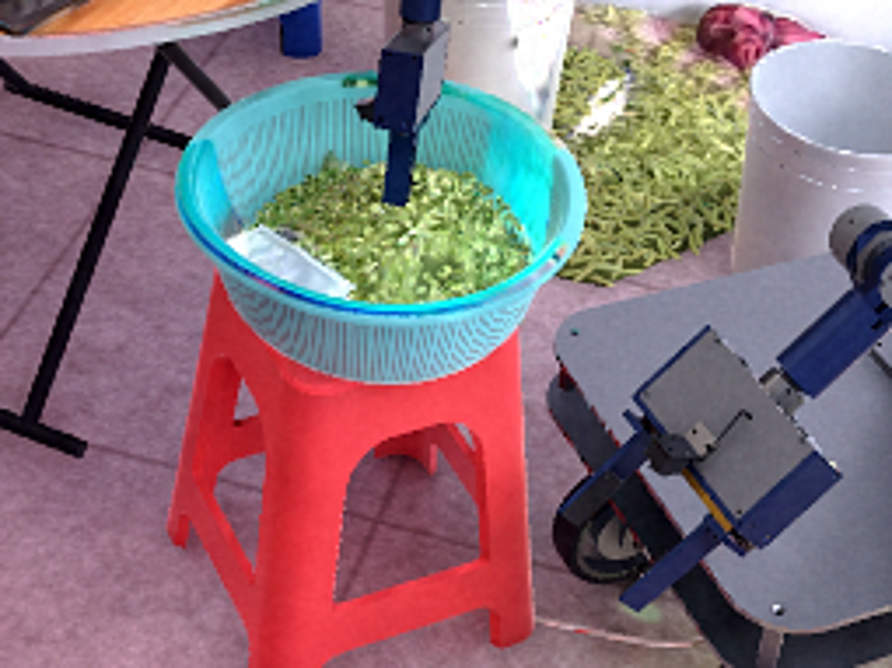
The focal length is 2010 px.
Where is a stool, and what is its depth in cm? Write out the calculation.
Position in the image: (278, 606)
Edges: (175, 481), (531, 549)
Span in pixels = √((531 - 175)² + (549 - 481)²) = 362 px
Real span ≈ 43.6 cm
Distance = focal length × real span / span in pixels = 2010 × 43.6 / 362 = 242.1 cm
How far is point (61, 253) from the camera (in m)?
2.94
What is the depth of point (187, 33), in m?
2.10
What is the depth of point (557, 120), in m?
3.31
